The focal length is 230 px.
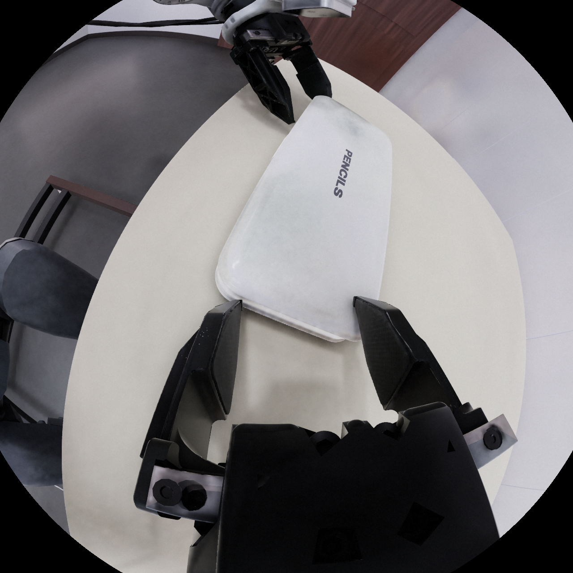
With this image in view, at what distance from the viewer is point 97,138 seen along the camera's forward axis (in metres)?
0.741

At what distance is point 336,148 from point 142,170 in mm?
1080

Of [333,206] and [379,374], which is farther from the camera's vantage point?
[333,206]

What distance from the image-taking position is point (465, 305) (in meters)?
0.210

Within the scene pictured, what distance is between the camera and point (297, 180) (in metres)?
0.115

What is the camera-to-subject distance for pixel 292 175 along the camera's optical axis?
0.115m

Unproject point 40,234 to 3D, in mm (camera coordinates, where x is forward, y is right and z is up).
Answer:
(485, -939, 198)

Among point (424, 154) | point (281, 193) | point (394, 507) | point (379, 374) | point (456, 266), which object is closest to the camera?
point (394, 507)

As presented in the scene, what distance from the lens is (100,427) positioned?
0.073 m

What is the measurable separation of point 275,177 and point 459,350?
243 millimetres

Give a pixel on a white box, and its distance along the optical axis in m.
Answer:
(334, 156), 0.131 m

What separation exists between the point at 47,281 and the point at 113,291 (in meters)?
0.173

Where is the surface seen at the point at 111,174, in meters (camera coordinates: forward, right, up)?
(0.752, -0.823, 0.526)

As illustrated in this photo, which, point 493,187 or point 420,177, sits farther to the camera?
point 493,187

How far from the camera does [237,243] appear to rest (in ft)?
0.318

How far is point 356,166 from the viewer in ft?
0.448

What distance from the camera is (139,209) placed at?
10.7 cm

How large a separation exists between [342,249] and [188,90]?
172.1 cm
